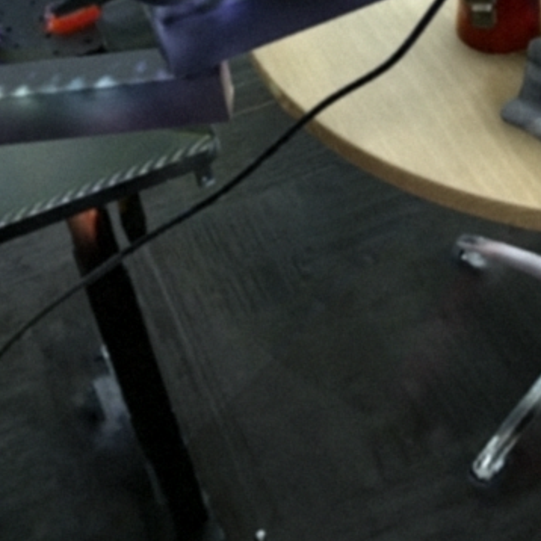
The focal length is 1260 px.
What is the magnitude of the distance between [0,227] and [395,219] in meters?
1.30

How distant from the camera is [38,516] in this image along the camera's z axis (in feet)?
6.04

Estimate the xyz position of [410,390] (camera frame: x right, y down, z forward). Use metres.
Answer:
(0.208, 0.178, 1.886)

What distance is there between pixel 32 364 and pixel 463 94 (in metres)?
1.06

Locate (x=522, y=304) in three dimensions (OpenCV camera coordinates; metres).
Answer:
(0.393, 0.054, 1.962)

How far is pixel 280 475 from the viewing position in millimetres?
1824

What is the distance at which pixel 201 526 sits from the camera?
5.544 ft

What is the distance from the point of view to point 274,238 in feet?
7.00

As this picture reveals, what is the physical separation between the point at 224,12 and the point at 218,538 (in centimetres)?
126.9

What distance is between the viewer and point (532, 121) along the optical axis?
1.12m

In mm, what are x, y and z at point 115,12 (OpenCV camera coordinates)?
(-126, -209, 1026)

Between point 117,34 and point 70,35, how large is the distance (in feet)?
0.12

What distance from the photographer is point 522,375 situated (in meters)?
1.87

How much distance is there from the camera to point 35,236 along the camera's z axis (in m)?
2.22

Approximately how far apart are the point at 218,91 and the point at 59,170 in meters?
0.42

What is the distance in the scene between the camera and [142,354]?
1.43 m

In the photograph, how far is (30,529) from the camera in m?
1.83
